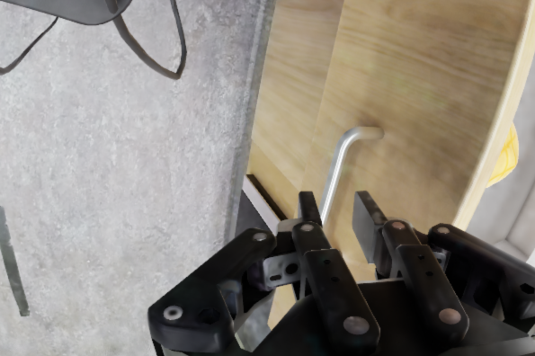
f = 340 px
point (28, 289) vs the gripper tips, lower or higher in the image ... lower
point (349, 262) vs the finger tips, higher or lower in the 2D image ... lower
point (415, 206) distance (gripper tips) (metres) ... 0.06
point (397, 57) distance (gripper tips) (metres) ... 0.10
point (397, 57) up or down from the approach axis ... up
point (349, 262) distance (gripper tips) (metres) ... 0.09
